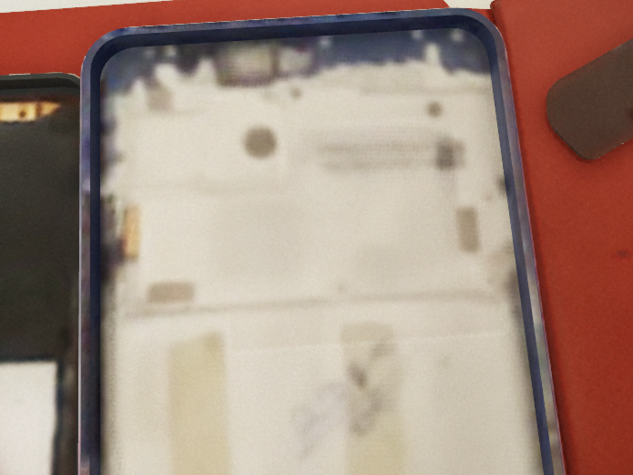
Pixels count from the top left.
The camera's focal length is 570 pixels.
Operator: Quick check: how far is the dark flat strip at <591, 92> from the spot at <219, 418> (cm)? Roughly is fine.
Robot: 11 centimetres.
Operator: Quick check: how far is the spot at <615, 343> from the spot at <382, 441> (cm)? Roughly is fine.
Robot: 6 centimetres.
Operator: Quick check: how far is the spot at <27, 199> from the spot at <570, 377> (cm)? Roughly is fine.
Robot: 12 centimetres.
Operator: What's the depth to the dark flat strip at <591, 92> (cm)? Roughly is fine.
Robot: 13 centimetres.
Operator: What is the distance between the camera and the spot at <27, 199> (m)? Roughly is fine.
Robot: 0.12 metres.
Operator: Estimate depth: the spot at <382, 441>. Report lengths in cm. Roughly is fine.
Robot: 9 centimetres.
